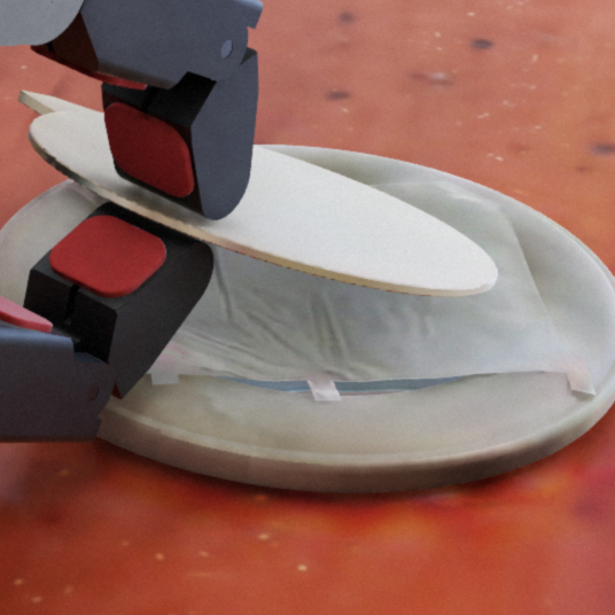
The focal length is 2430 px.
Prompt: Give the depth of the spot at pixel (286, 224) relative to the camera. Answer in m. No need to be exact. Digits only.
Response: 0.83

Prompt: Give the depth of the off-white round board near (381, 227) relative to the camera. Answer in m. No need to be exact. Digits only.
Response: 0.88

Prompt: Give the depth of the spot at pixel (565, 294) relative to the camera. Answer in m. No need to be exact. Digits only.
Response: 0.90

Prompt: Give the depth of the spot at pixel (187, 426) relative to the camera. Answer in m. No need to be exact. Digits only.
Response: 0.80

Prompt: Give the depth of the spot at pixel (139, 359) relative to the camera. Answer in m. No need to be exact. Digits only.
Response: 0.79

